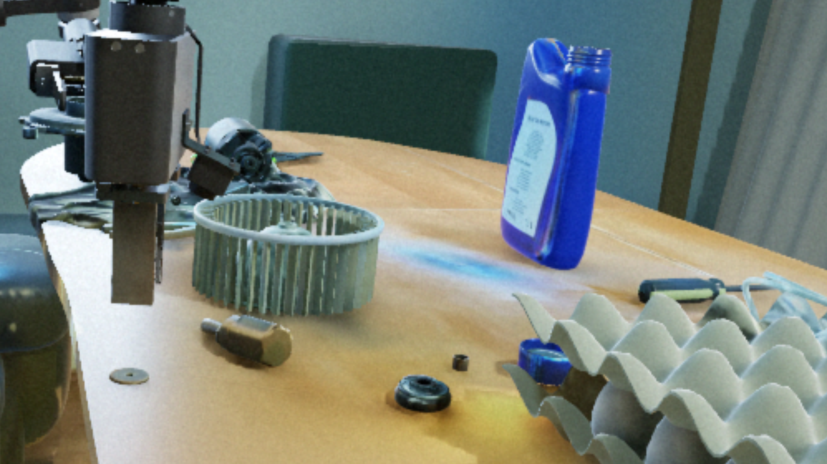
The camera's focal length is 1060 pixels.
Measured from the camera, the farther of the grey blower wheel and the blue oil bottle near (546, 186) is the blue oil bottle.
